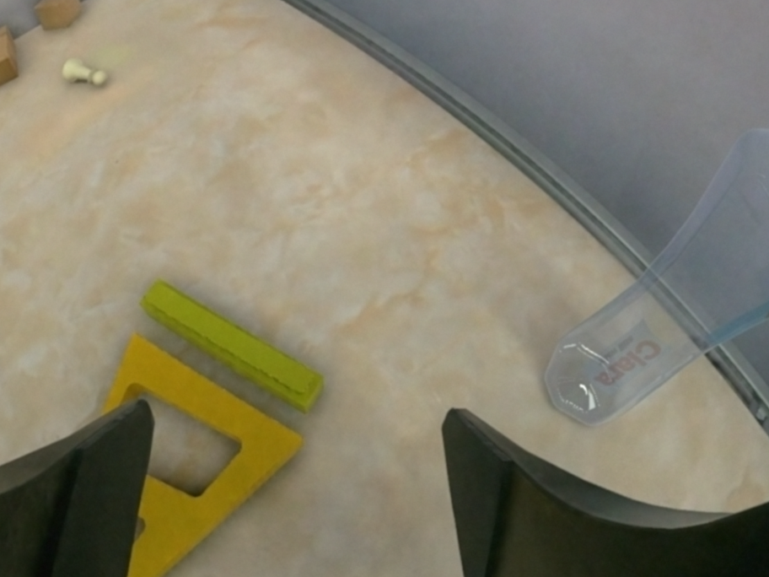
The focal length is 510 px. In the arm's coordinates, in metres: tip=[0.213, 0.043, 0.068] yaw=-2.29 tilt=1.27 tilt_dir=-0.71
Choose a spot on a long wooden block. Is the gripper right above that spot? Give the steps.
Long wooden block: at (1, 58)
Spot straight below the gripper: (311, 460)
Gap right in the picture ≈ -0.278 m
Gap up in the picture ≈ 0.305 m
Picture right, in the arm's axes = (cos(yaw), sin(yaw)) = (cos(-2.29), sin(-2.29)) = (-0.659, -0.752)
Picture up, in the arm's axes = (-sin(yaw), cos(yaw)) = (0.752, -0.659)
Move = gap right × picture right + gap up × picture up = -0.278 × (-0.659, -0.752) + 0.305 × (0.752, -0.659) = (0.413, 0.008) m
New position = tip + move = (0.213, 0.043) + (0.413, 0.008) = (0.626, 0.051) m
Length of the move = √(0.413² + 0.008²) = 0.413 m
Lined up (within 0.02 m)? 0.413 ≥ 0.02, so no
